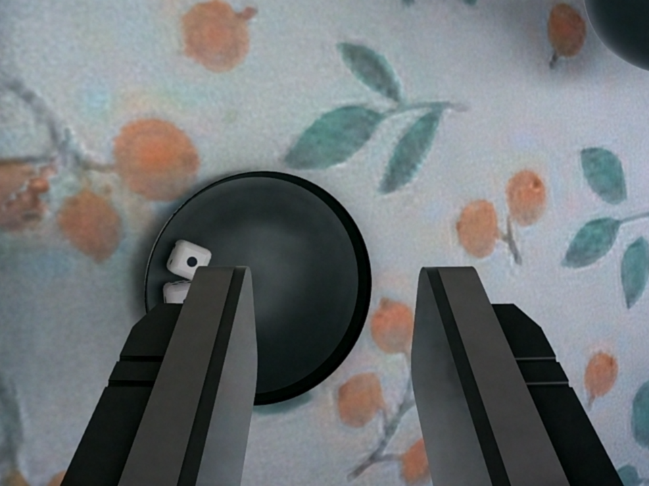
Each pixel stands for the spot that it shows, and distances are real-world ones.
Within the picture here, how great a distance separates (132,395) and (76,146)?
6.11 inches

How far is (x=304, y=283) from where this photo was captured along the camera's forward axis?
228mm

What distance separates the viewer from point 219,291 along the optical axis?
7.5cm

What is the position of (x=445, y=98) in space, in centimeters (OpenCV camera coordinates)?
(5.1, -6.1, 25.4)

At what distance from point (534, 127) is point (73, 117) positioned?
19.4 cm

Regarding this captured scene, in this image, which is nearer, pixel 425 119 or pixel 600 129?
pixel 425 119

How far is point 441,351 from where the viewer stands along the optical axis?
0.232ft

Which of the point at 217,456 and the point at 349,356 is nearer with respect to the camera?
the point at 217,456

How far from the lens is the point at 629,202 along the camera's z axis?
0.30 meters

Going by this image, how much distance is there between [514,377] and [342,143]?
0.18m

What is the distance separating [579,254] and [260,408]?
16.9 cm

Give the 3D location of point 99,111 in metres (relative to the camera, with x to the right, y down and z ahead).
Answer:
(-0.075, -0.044, 0.201)

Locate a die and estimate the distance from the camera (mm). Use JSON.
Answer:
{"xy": [181, 253], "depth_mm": 200}

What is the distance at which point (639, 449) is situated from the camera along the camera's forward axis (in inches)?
12.37

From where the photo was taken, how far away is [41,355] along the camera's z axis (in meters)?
0.20

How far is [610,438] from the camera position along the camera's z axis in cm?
30.6

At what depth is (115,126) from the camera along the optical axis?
8.02 inches

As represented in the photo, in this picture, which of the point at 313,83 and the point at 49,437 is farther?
the point at 313,83
